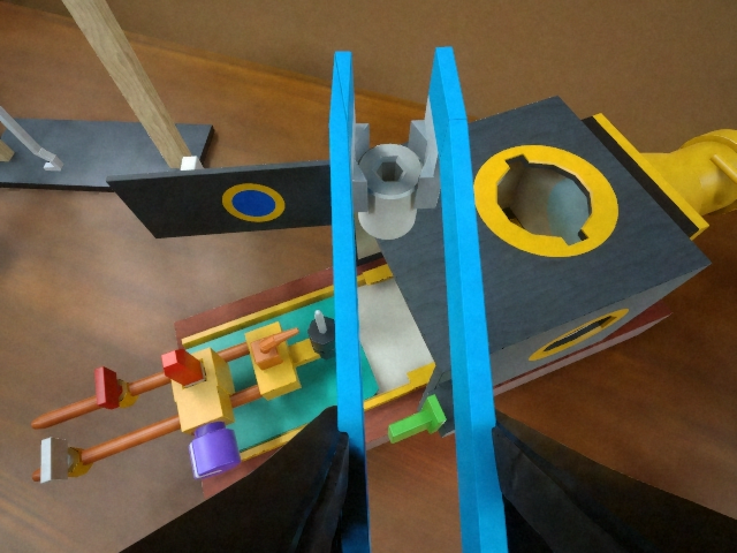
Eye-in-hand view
[request] Which is farther from the spot the photo was taken from, the surface at <510, 47> or the thumbscrew at pixel <212, 448>?
[a] the thumbscrew at pixel <212, 448>
[b] the surface at <510, 47>
[reply] [b] the surface at <510, 47>
[request] I want to know how far the rod assembly at pixel <219, 403> is from the camera.
[a] 0.12 meters
[b] 0.24 meters
[reply] [b] 0.24 meters
[request] Would you say the orange block at pixel <268, 353> or the surface at <159, 159> is farther from the camera?
[a] the orange block at pixel <268, 353>
[b] the surface at <159, 159>
[reply] [b] the surface at <159, 159>
[request] How much distance separates the camera from the surface at <559, 194>?
[a] 0.29 meters
[b] 0.10 meters
[c] 0.17 meters
[d] 0.06 meters
[reply] [a] 0.29 meters
